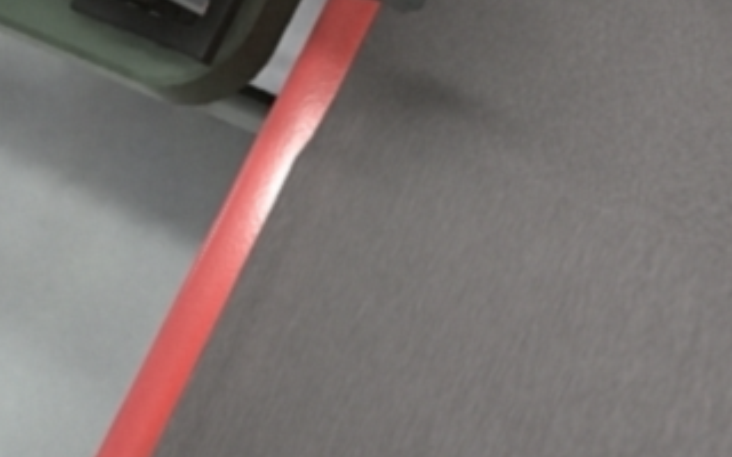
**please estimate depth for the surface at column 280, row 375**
19.6 inches.

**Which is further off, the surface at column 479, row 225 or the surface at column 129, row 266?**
The surface at column 129, row 266.

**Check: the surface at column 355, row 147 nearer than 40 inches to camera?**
Yes.

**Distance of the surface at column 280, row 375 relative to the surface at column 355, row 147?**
4.7 inches.

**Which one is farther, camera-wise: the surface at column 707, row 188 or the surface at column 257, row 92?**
The surface at column 257, row 92.

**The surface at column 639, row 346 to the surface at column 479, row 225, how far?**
3.7 inches.

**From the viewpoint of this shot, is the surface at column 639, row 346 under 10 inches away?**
No.

